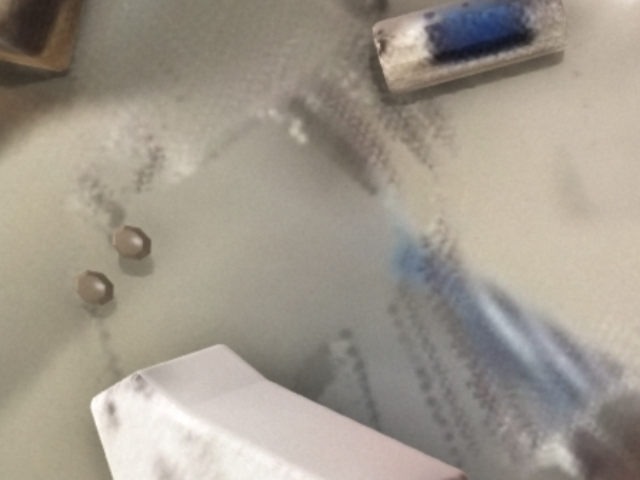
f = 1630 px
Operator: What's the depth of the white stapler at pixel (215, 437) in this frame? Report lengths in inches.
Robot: Approximately 10.6 in.
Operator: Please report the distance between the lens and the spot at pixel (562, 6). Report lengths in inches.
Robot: The spot at pixel (562, 6) sits about 11.3 in away.
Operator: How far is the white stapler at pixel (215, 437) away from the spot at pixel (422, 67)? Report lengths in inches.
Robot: They're about 3.0 in apart.
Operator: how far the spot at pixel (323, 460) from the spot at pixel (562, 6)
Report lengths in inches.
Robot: Looks like 3.6 in.
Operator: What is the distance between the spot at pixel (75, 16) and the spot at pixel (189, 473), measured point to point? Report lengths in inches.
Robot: I'd say 3.5 in.
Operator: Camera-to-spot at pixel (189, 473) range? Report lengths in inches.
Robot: Close to 10.9 in.
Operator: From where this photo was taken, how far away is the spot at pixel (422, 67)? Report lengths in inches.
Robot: Close to 11.5 in.
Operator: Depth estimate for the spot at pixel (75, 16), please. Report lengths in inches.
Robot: Maybe 12.1 in.
